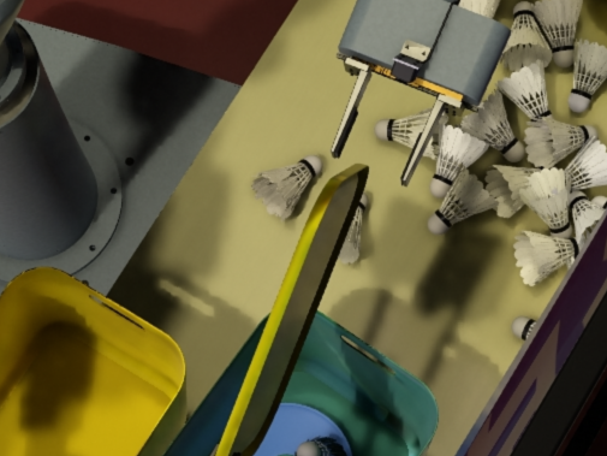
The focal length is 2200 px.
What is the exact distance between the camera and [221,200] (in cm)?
267.1

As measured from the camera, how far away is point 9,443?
101.95 inches

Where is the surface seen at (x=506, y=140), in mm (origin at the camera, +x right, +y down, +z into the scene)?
(244, -106, 2651)

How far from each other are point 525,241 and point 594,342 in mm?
880

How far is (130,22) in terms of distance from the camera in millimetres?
3528

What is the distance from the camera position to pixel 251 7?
3.530 metres

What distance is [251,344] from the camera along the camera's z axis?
244.0 centimetres

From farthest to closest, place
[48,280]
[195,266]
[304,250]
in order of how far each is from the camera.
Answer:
[195,266] > [48,280] > [304,250]

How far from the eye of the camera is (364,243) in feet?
8.695

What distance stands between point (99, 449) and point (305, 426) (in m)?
0.244

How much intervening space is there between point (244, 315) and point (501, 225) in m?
0.328

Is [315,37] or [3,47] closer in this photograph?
[3,47]

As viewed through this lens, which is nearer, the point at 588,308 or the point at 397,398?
the point at 588,308

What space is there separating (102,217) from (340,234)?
32.44 inches

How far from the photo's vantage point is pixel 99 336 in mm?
2608

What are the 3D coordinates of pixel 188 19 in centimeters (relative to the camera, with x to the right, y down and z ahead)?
(-18.4, -33.2, 352.7)

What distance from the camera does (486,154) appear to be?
2.678 meters
